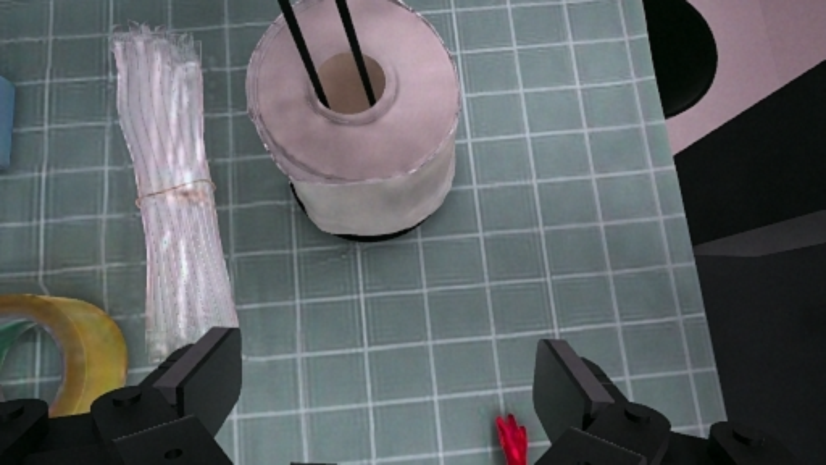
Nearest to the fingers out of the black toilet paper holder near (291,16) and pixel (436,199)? black toilet paper holder near (291,16)
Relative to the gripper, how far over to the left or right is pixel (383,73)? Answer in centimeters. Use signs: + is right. -0.8
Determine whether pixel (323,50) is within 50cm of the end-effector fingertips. Yes
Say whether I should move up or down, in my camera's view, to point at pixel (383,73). up
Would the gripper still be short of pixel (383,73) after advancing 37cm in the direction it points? No
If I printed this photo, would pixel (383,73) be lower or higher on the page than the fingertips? Higher
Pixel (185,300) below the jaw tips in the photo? No
